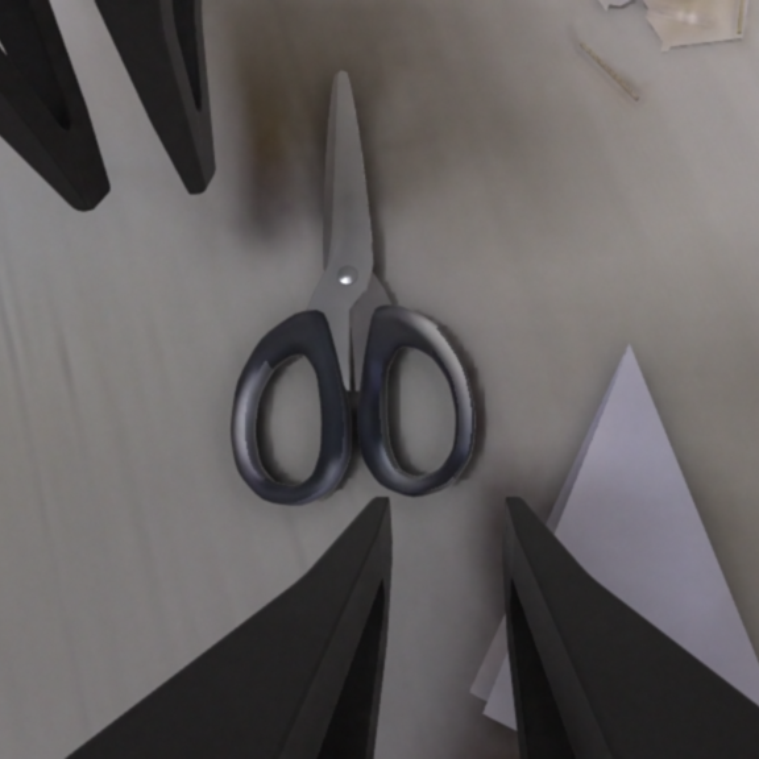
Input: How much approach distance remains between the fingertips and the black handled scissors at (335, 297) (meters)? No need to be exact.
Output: 0.07 m.
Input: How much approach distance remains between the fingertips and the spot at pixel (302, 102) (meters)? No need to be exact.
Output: 0.12 m.
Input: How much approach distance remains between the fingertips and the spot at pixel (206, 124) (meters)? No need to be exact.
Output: 0.05 m.
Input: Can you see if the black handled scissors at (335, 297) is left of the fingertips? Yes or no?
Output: Yes.
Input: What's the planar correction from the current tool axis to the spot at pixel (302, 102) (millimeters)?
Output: 45 mm left and 64 mm up.
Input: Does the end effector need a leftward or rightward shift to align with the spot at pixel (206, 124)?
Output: Left.
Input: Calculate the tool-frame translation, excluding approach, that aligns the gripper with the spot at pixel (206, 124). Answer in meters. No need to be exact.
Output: 0.05 m left and 0.06 m up.
